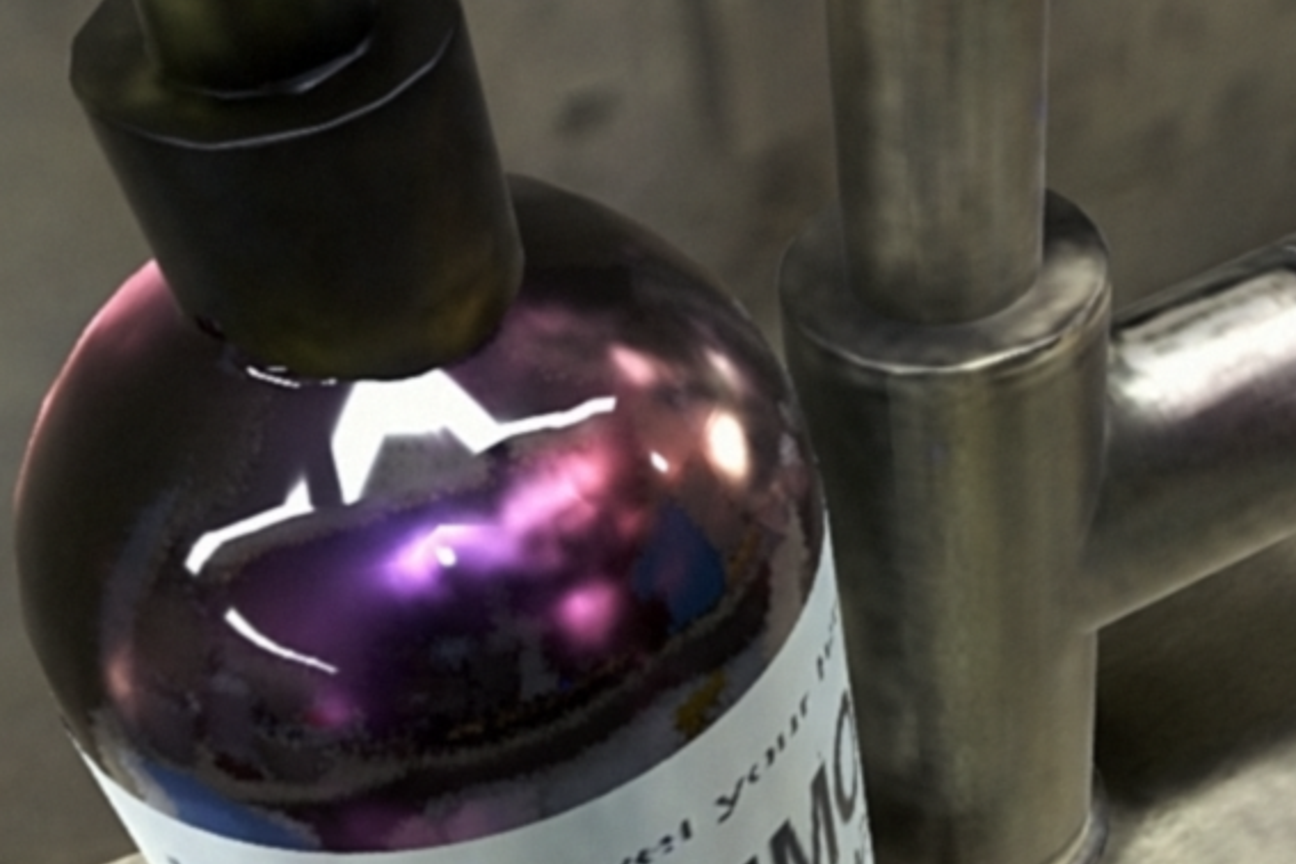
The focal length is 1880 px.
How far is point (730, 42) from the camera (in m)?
0.250
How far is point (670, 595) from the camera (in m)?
0.152
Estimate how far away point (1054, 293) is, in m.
0.211
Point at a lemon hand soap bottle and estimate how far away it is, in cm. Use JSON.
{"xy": [300, 485], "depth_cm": 14.4}
